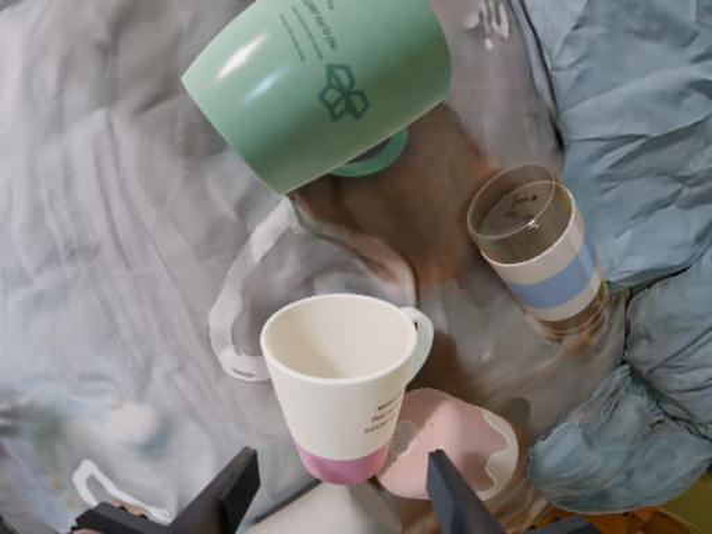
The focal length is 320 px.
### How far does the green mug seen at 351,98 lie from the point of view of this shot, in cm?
About 9.8 centimetres

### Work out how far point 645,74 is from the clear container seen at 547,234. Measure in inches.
About 7.2 inches

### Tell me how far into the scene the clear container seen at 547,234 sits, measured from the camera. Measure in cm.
About 15.8 centimetres

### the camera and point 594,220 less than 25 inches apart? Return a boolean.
True

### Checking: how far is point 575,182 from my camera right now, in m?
About 0.237 metres

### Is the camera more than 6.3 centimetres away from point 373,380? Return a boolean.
True

